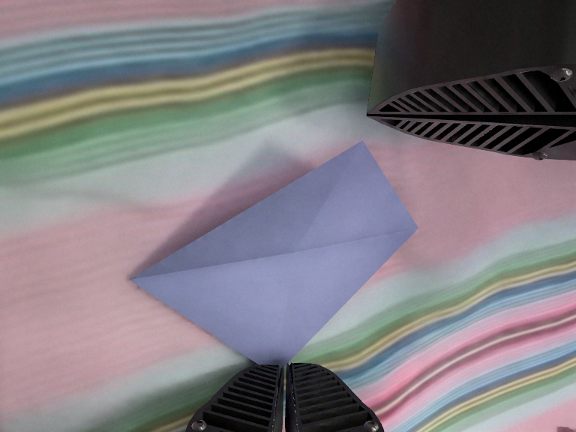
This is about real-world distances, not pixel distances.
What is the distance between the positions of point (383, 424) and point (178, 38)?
18.2cm

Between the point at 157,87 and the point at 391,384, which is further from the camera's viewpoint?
the point at 391,384

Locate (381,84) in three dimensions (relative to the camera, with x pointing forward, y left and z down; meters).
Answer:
(0.140, -0.022, -0.031)

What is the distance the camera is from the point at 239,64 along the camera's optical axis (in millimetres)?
147

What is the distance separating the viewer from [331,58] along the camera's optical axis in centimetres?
15.9

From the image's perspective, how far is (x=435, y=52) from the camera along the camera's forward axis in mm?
126

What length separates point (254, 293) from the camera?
0.177 m

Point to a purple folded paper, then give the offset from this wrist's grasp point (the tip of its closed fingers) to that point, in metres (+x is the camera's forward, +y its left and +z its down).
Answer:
(336, 215), offset (-0.031, -0.015, -0.059)

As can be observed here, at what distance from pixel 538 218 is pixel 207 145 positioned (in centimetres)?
14.9

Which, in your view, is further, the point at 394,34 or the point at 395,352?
the point at 395,352

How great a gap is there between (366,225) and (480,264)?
0.241ft

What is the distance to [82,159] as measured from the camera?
138mm

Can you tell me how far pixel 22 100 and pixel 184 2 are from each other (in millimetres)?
41

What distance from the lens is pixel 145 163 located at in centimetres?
14.6

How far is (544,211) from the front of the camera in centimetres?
23.8

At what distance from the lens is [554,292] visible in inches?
10.60

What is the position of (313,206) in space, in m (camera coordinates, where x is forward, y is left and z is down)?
(0.159, -0.007, -0.002)

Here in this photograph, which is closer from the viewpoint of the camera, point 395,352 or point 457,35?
point 457,35
